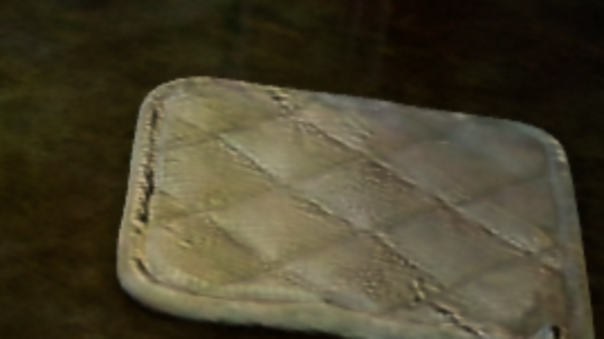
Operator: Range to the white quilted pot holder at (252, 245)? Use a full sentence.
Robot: The distance between the lens and the white quilted pot holder at (252, 245) is 1079 millimeters.
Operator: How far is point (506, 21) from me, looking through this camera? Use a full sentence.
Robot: Seen from the camera, point (506, 21) lies at a depth of 1346 millimeters.
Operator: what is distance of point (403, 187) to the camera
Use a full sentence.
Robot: From the viewpoint of this photo, point (403, 187) is 1140 millimeters away.
